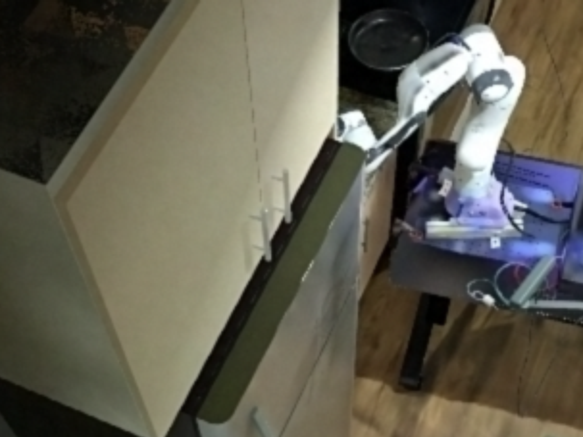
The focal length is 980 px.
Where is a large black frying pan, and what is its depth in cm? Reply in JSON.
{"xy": [389, 45], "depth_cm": 336.7}
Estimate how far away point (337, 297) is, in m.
2.48
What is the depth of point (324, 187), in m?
2.18
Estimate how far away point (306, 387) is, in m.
2.53
